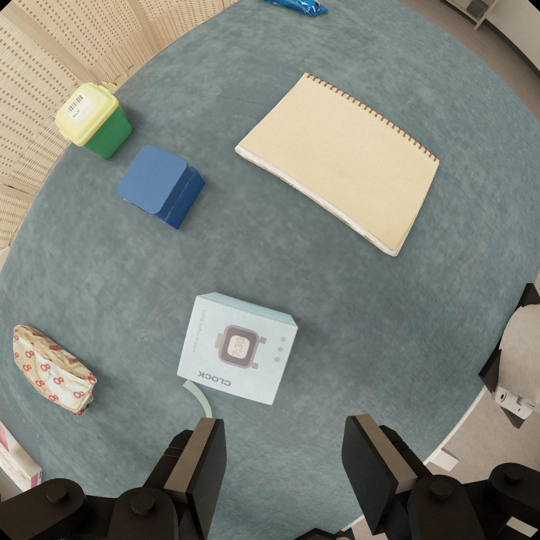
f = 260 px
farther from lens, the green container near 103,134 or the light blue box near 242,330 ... the green container
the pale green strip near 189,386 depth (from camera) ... 247 mm
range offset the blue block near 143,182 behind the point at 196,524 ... 175 mm
